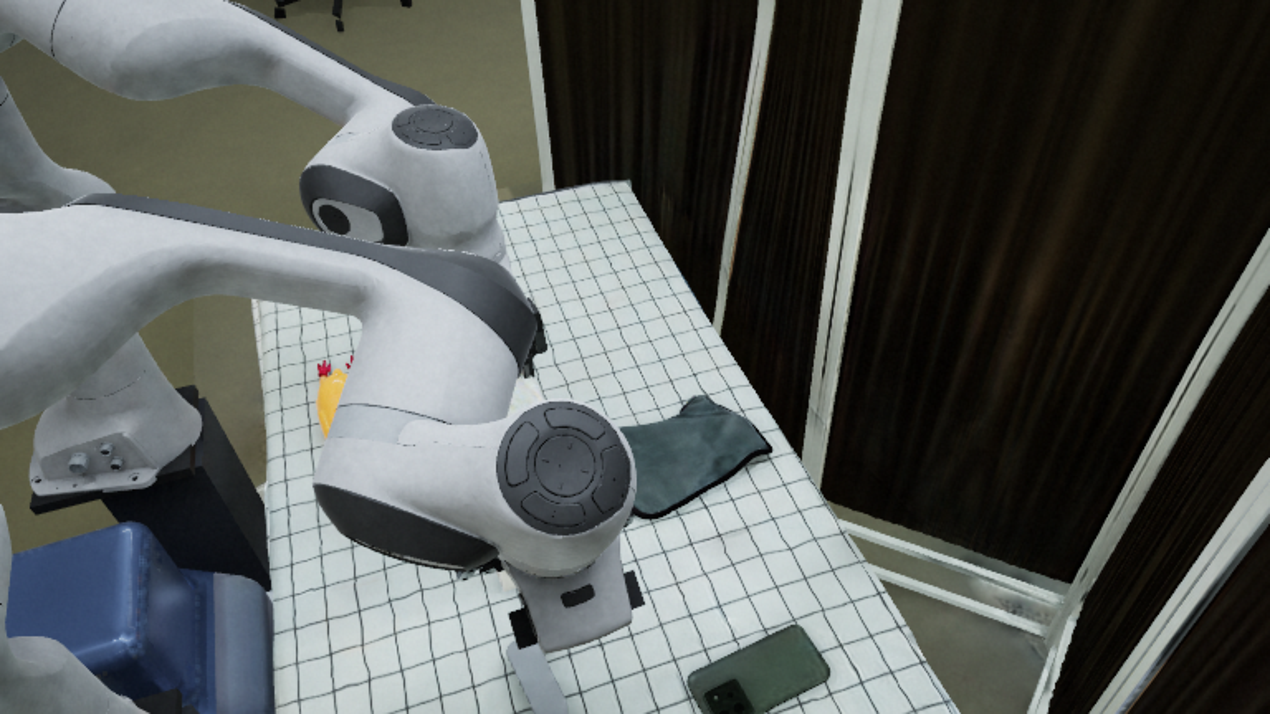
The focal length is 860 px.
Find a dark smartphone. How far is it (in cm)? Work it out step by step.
Position in the image: (776, 658)
Opposite edges: (698, 707), (816, 648)
Apparent size = sqrt((816 - 698)^2 + (707 - 648)^2) = 132 px
Real size: about 15.2 cm
Depth = focal length * real size / apparent size = 860 * 15.2 / 132 = 99.0 cm
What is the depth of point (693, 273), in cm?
197.6
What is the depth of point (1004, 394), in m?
1.370
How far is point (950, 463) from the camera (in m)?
1.531
